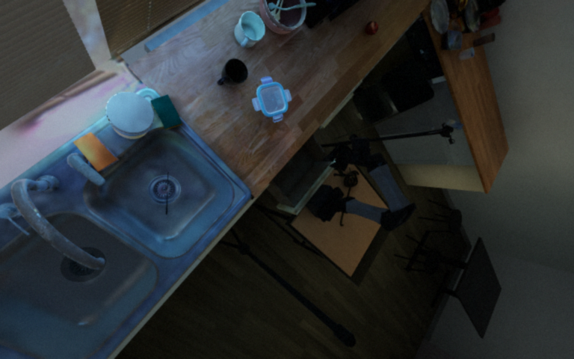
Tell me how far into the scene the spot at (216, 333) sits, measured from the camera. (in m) ~1.95 metres.
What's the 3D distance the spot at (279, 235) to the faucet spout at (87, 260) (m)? ~1.75 metres.
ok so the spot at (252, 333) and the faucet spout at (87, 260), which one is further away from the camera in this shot The spot at (252, 333).
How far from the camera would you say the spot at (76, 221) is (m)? ~0.86 metres.
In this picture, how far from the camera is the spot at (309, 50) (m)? ~1.13 metres.
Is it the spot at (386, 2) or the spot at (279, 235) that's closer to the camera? The spot at (386, 2).
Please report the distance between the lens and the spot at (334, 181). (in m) ~1.46 metres.
